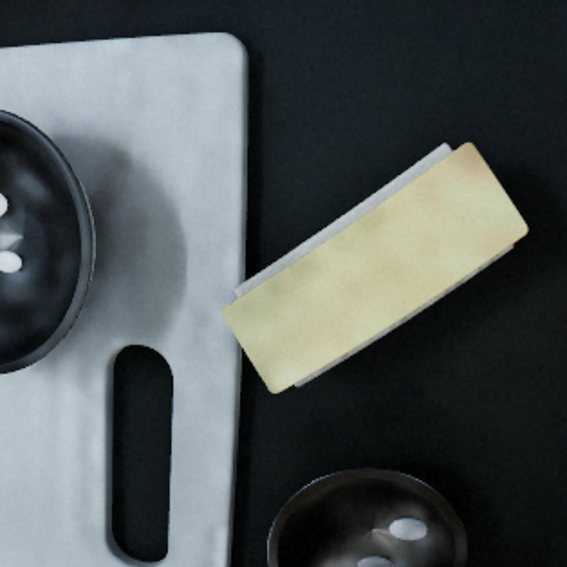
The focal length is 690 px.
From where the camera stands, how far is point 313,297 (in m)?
0.17

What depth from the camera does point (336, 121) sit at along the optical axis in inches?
7.81

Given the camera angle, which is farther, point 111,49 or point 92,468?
point 92,468

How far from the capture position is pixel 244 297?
17.7cm

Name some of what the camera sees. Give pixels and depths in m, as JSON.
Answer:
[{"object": "yellow block", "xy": [291, 336], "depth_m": 0.176}]

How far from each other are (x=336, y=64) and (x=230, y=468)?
0.13 metres

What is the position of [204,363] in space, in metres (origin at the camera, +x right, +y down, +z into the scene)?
(-0.023, 0.025, 0.209)

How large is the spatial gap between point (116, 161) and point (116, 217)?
1.7cm

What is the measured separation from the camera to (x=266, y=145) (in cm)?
20.4

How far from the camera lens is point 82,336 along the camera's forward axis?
0.22 metres

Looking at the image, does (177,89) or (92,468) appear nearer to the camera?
(177,89)

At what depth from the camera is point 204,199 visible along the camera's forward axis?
202 millimetres

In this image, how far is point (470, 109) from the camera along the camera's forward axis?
19.0 centimetres

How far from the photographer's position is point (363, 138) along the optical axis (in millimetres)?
198

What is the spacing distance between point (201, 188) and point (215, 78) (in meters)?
0.03

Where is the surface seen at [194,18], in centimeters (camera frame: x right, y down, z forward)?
(-2.7, -8.2, 20.3)

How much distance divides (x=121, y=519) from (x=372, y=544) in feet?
0.28
